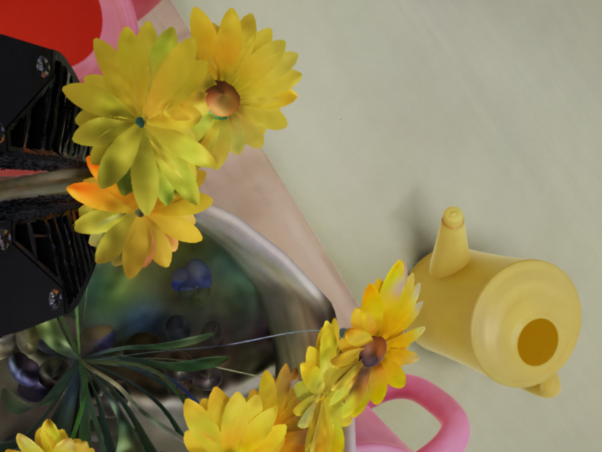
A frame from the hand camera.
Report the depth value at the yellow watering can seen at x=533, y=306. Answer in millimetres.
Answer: About 457 millimetres
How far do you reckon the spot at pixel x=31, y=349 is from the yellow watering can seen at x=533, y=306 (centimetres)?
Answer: About 35.4 centimetres
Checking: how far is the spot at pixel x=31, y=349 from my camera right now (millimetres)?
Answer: About 230 millimetres
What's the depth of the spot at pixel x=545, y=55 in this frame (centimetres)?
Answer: About 57.7 centimetres
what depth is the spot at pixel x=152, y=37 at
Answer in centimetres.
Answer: About 14.5 centimetres
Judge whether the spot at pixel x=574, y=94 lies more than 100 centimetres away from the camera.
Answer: No
